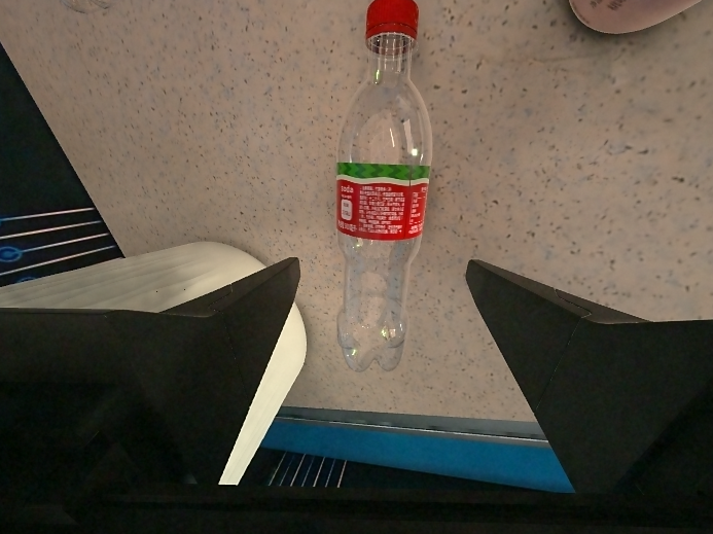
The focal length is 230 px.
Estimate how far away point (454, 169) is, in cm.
17.2
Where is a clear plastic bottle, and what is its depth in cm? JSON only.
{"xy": [378, 233], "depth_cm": 13.9}
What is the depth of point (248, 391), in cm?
7.1
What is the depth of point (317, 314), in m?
0.26
